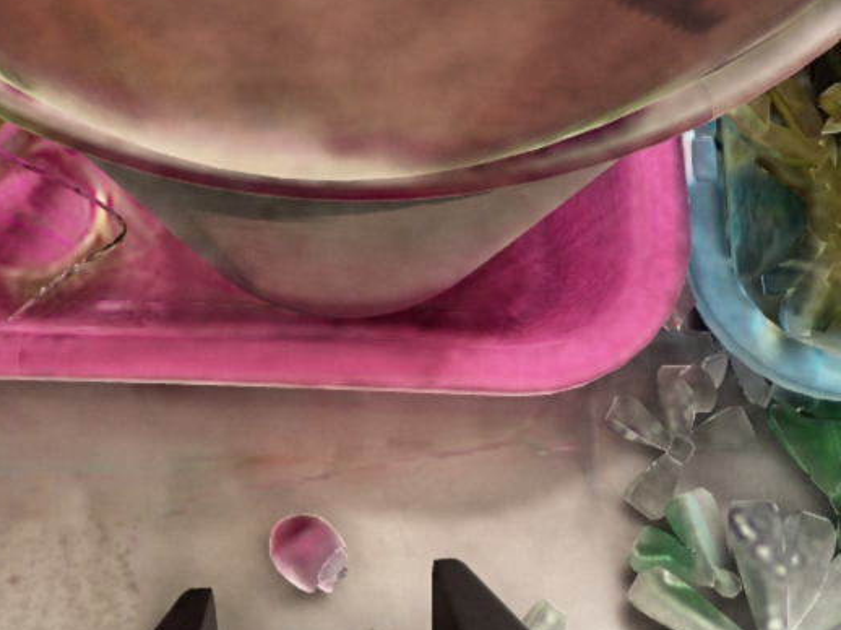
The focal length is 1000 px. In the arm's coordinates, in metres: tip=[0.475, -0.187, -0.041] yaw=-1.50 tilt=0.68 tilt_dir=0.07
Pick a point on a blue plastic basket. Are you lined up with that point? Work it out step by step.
Blue plastic basket: at (708, 205)
Going straight down, the gripper lands at: (324, 609)
Offset right in the picture ~ 0.047 m
Offset up in the picture ~ 0.044 m
Picture right, in the arm's axes = (cos(yaw), sin(yaw)) = (cos(-1.50), sin(-1.50)) = (0.071, -0.997)
Picture up, in the arm's axes = (-sin(yaw), cos(yaw)) = (0.997, 0.071)
Move = offset right * picture right + offset up * picture up = 0.047 * (0.071, -0.997) + 0.044 * (0.997, 0.071) = (0.047, -0.044) m
Goal = tip + move = (0.475, -0.187) + (0.047, -0.044) = (0.522, -0.231) m
Length of the move = sqrt(0.047**2 + (-0.044)**2) = 0.064 m
Lined up (within 0.02 m)? 0.064 >= 0.02, so no
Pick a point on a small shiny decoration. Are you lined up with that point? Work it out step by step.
Small shiny decoration: at (708, 564)
Going straight down, the gripper lands at: (324, 609)
Offset right in the picture ~ 0.048 m
Offset up in the picture ~ 0.004 m
Picture right, in the arm's axes = (cos(yaw), sin(yaw)) = (cos(-1.50), sin(-1.50)) = (0.071, -0.997)
Picture up, in the arm's axes = (-sin(yaw), cos(yaw)) = (0.997, 0.071)
Move = offset right * picture right + offset up * picture up = 0.048 * (0.071, -0.997) + 0.004 * (0.997, 0.071) = (0.007, -0.048) m
Goal = tip + move = (0.475, -0.187) + (0.007, -0.048) = (0.482, -0.235) m
Length of the move = sqrt(0.007**2 + (-0.048)**2) = 0.049 m
Lined up (within 0.02 m)? 0.049 >= 0.02, so no
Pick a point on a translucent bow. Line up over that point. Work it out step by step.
Translucent bow: at (711, 439)
Going straight down, the gripper lands at: (324, 609)
Offset right in the picture ~ 0.051 m
Offset up in the picture ~ 0.018 m
Picture right, in the arm's axes = (cos(yaw), sin(yaw)) = (cos(-1.50), sin(-1.50)) = (0.071, -0.997)
Picture up, in the arm's axes = (-sin(yaw), cos(yaw)) = (0.997, 0.071)
Move = offset right * picture right + offset up * picture up = 0.051 * (0.071, -0.997) + 0.018 * (0.997, 0.071) = (0.022, -0.050) m
Goal = tip + move = (0.475, -0.187) + (0.022, -0.050) = (0.497, -0.237) m
Length of the move = sqrt(0.022**2 + (-0.050)**2) = 0.055 m
Lined up already (within 0.02 m)? 0.055 >= 0.02, so no
